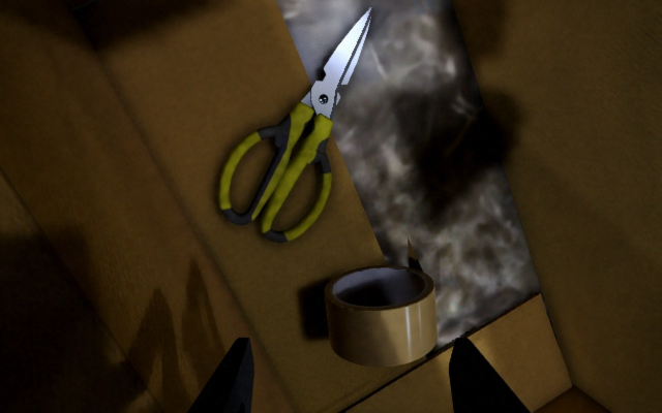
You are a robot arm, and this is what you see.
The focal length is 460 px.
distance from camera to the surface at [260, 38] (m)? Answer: The depth is 0.364 meters.
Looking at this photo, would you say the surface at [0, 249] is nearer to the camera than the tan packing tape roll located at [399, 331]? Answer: yes
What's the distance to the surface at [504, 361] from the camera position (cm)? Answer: I'd estimate 48.9 centimeters.
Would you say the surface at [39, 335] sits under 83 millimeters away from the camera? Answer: no
